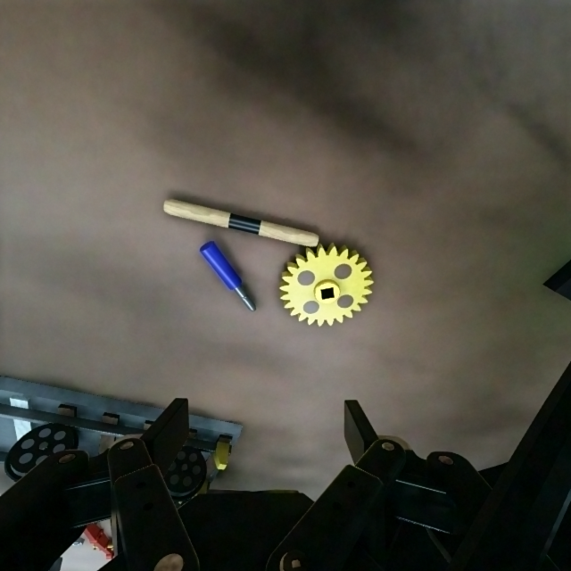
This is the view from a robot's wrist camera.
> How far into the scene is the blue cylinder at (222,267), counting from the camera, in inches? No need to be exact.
Looks like 8 in.
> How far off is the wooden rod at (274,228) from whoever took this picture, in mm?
About 184 mm.
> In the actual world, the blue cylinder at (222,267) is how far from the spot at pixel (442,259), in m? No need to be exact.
Looks like 0.18 m.
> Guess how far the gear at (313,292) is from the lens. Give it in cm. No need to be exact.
21 cm, roughly.
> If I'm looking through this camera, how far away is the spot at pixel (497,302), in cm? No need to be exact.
Estimated at 24 cm.
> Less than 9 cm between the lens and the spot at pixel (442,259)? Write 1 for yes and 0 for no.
0
